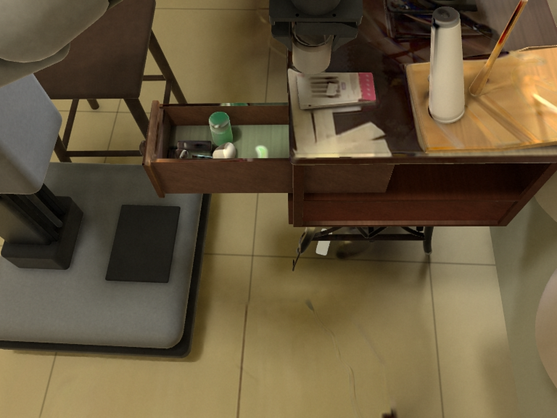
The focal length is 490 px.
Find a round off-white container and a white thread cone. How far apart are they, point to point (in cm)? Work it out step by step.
Round off-white container: pixel (306, 61), depth ≈ 62.8 cm
White thread cone: pixel (444, 93), depth ≈ 59.6 cm
Offset in the image plane ≈ 17.3 cm
Depth offset = 62.8 - 59.6 = 3.2 cm
Straight-line distance = √(offset in the image plane² + depth offset²) = √(17.3² + 3.2²) = 17.6 cm
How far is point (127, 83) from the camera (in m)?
1.123
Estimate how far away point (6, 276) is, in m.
1.157
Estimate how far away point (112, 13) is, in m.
1.228
